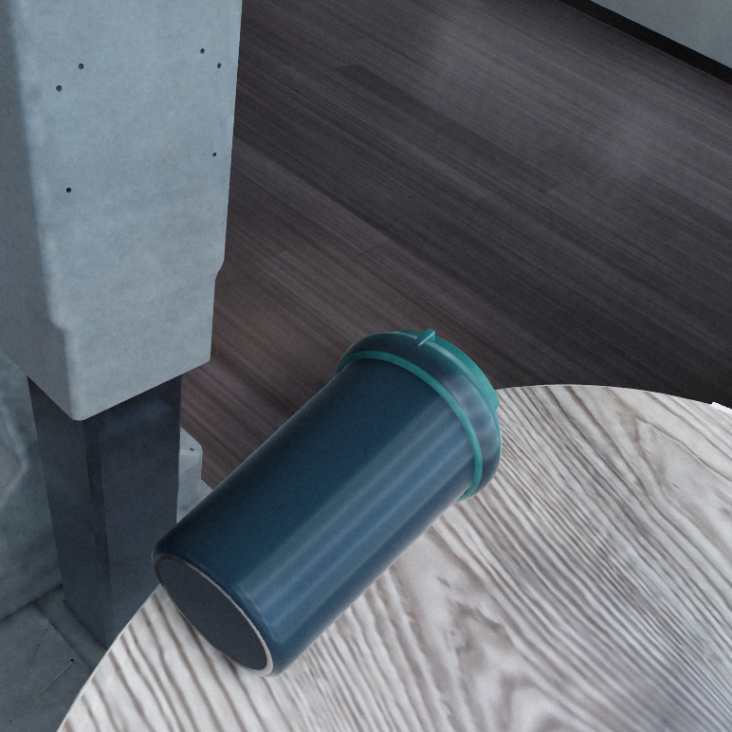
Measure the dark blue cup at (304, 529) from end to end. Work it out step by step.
Real span ≈ 14.7 cm
Endpoints: (200, 634), (473, 361)
Span in the image = √((473 - 200)² + (634 - 361)²) = 386 px
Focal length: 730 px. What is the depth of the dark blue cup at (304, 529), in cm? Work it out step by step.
Depth = focal length · real span / span in the image = 730 · 14.7 / 386 = 27.8 cm
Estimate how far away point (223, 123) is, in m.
0.626
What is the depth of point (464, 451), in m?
0.297
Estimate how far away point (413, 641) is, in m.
0.304
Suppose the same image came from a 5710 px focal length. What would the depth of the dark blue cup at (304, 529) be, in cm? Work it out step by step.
Depth = focal length · real span / span in the image = 5710 · 14.7 / 386 = 217.5 cm
